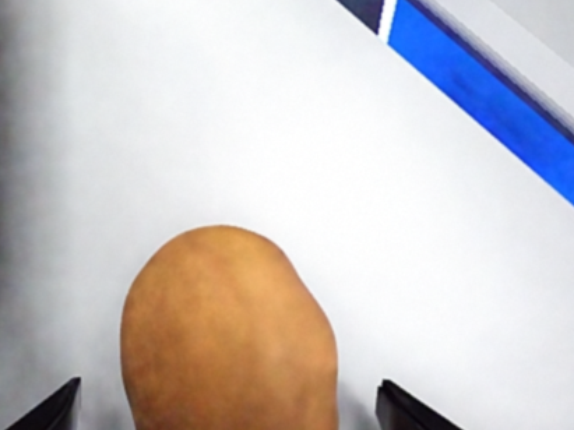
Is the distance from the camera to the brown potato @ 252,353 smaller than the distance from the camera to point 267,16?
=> Yes
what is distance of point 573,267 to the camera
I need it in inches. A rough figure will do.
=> Its depth is about 7 inches.
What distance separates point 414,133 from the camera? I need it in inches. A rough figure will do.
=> That's 8 inches.
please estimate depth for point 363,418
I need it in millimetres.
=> It's 176 millimetres away.
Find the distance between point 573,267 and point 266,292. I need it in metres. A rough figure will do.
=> Around 0.12 metres, point to point.
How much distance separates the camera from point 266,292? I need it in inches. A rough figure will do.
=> The depth is 5 inches.
